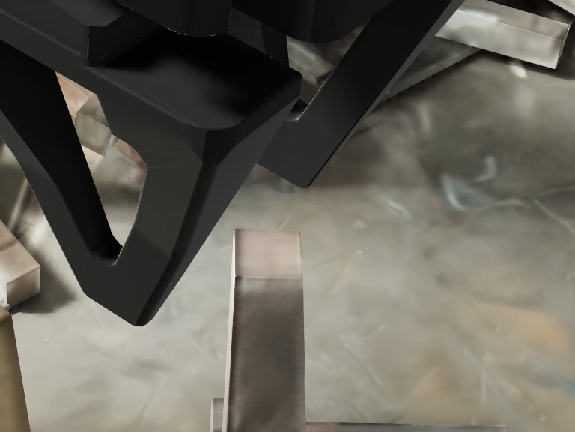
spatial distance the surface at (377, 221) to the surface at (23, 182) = 15.4 cm.
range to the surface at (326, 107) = 28.6 cm.
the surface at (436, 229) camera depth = 63.7 cm.
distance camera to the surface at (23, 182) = 64.0 cm.
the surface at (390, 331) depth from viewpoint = 59.2 cm.
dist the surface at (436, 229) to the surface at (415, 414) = 10.3 cm.
